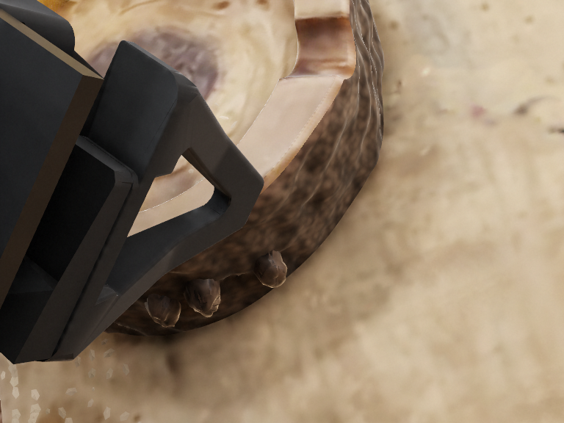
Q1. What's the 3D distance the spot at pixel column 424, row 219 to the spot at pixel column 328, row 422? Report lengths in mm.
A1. 73 mm

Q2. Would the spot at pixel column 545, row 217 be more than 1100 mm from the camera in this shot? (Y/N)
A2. N

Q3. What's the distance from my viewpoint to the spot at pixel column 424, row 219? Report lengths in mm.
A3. 453 mm

